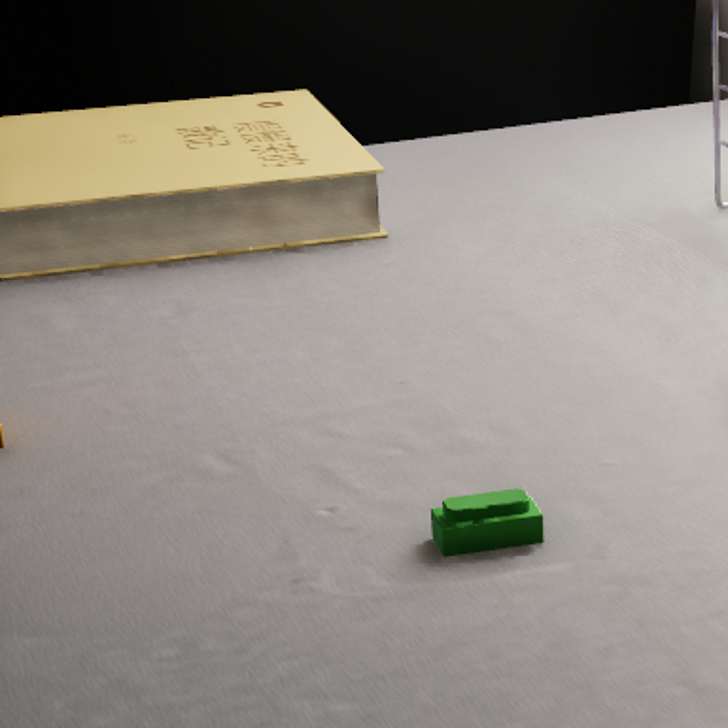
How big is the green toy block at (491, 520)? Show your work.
Physical size ≈ 3.2 cm
Opposite edges: (431, 529), (542, 513)
Size in the image = sqrt((542 - 431)^2 + (529 - 513)^2) = 112 px
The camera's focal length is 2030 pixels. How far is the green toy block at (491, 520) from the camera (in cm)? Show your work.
Depth = focal length * physical size / size in the image = 2030 * 3.2 / 112 = 58.0 cm
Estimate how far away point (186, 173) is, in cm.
85.1
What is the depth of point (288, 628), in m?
0.540
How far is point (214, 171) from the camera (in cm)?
85.4
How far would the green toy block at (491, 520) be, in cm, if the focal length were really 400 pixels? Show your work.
Depth = focal length * physical size / size in the image = 400 * 3.2 / 112 = 11.4 cm
